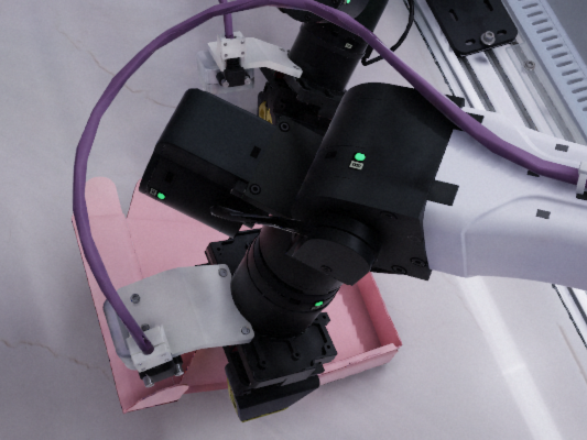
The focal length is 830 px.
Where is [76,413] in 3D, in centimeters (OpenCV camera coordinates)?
(-17.4, 15.5, 66.7)

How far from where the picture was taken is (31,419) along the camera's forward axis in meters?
0.66

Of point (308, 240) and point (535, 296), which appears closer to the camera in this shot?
point (308, 240)

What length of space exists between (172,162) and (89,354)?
319 millimetres

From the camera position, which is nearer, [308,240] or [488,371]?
[308,240]

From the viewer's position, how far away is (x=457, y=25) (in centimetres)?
84.4

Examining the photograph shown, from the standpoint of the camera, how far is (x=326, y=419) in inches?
26.67

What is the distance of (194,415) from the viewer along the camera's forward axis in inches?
26.45

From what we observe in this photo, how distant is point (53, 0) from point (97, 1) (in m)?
0.04

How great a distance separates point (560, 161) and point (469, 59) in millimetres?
520

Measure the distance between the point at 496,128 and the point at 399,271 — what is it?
0.08 metres

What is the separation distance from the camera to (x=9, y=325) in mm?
693

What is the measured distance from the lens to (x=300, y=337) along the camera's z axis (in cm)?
51.4

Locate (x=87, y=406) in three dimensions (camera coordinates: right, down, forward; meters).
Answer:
(-0.166, 0.150, 0.669)

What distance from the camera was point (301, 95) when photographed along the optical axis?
665mm

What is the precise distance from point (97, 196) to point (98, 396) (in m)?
0.17

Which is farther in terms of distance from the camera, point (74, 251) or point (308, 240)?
point (74, 251)

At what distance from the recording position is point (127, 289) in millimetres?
494

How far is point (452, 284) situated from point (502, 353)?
74mm

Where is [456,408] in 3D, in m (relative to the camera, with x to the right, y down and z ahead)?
(0.136, 0.158, 0.688)

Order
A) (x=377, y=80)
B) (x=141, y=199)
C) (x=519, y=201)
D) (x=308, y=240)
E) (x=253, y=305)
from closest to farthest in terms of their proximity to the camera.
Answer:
(x=519, y=201) → (x=308, y=240) → (x=253, y=305) → (x=141, y=199) → (x=377, y=80)

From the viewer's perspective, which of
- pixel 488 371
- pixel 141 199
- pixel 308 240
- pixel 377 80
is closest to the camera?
pixel 308 240

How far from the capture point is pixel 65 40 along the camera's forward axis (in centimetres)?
81.4
